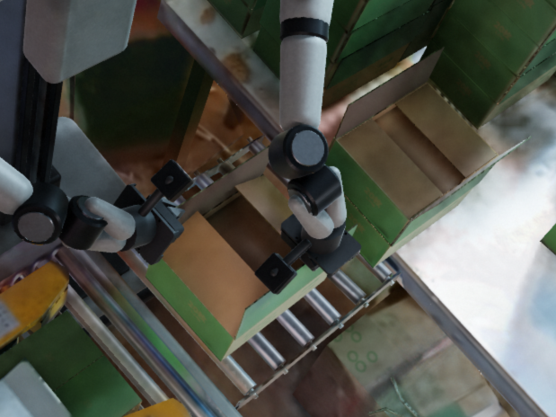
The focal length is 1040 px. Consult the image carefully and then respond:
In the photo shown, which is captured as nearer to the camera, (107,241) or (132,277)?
(107,241)

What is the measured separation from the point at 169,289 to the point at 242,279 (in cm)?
12.9

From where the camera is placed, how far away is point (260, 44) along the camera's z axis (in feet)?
6.586

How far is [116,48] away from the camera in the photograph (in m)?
1.756

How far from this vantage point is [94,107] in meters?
2.746

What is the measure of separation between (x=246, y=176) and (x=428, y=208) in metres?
0.299

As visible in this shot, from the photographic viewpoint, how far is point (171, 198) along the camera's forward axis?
139.6cm

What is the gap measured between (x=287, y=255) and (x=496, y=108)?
2.541ft

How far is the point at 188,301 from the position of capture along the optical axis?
157.1 centimetres

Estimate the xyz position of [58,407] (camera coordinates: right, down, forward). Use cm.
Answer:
(-31.5, 28.6, 150.2)

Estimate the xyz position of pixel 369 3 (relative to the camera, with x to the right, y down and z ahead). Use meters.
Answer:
(0.150, -0.336, 1.706)

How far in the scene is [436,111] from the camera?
72.29 inches

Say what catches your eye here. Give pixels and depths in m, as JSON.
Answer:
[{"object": "metal conveyor roller", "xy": [137, 378], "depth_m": 1.680}, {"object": "grey roller conveyor", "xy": [366, 300], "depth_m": 1.858}, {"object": "green cardboard box", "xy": [420, 144], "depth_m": 1.817}]

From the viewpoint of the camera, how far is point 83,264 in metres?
1.802

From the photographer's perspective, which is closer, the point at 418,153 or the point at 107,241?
the point at 107,241

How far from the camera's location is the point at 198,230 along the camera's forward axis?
1.564m

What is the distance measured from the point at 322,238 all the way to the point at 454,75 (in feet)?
2.516

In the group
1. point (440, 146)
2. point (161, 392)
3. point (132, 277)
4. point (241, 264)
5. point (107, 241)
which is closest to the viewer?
point (107, 241)
